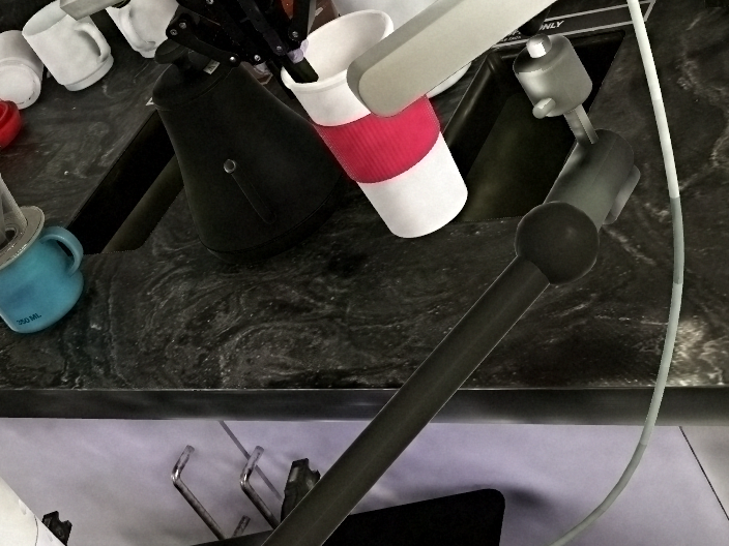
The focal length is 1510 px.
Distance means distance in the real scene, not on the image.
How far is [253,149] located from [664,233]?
37.3 cm

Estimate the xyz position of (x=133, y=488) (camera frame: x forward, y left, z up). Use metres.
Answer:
(1.451, 0.223, -0.208)

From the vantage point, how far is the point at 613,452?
109.0 cm

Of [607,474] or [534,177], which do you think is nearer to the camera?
[607,474]

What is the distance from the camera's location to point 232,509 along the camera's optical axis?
1.395 meters

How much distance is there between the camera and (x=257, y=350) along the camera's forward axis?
4.047 feet

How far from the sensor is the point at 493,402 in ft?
3.521

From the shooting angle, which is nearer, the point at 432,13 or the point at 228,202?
the point at 432,13

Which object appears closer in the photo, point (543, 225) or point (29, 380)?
point (543, 225)

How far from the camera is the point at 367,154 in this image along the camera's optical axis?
110.3cm

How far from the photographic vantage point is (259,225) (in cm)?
130.3

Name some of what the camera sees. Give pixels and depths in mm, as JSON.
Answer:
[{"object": "coffee dripper", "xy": [15, 232], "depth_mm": 1376}, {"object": "black gooseneck kettle", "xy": [249, 135], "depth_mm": 1284}]

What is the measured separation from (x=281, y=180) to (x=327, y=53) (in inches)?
7.32

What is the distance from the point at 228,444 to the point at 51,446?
0.239 m

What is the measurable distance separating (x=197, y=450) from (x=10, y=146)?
617 millimetres

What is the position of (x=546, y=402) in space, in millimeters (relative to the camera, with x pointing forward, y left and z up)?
(1047, -125, -90)

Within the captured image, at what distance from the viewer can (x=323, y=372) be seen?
1.168m

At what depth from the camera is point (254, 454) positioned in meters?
1.288
